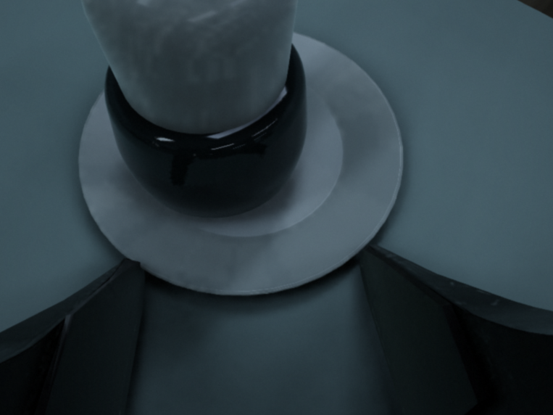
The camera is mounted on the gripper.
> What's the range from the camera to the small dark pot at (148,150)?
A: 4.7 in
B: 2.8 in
A
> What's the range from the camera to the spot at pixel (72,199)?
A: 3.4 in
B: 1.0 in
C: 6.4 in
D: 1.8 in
C
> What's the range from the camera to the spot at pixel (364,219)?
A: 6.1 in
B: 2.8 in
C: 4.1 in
A
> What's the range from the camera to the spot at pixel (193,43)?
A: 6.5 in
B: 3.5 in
B
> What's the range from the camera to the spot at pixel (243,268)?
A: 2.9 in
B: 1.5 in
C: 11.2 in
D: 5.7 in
D
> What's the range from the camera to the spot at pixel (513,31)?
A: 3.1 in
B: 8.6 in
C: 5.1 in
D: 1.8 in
B
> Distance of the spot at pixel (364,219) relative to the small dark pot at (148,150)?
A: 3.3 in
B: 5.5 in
A
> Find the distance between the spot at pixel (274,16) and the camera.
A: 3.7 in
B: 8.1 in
A
